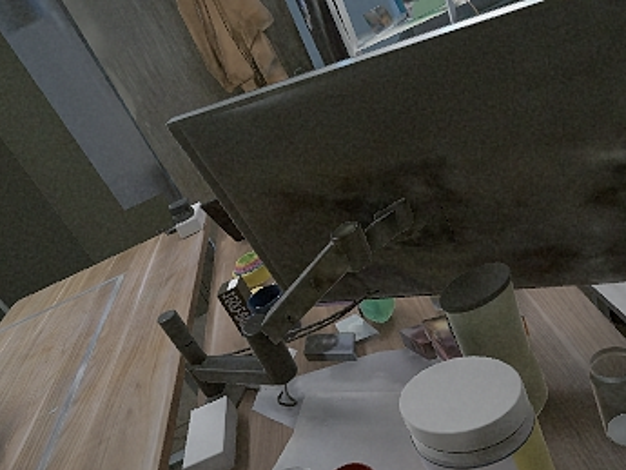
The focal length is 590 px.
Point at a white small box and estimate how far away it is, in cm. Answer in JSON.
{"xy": [200, 465], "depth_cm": 91.8}
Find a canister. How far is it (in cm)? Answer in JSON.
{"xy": [443, 416], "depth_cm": 55.6}
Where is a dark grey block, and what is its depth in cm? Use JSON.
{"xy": [349, 347], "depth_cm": 103.7}
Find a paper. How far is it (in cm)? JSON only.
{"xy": [385, 374], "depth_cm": 96.5}
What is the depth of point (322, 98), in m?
0.703
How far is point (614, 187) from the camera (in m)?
0.644
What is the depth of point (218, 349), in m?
1.267
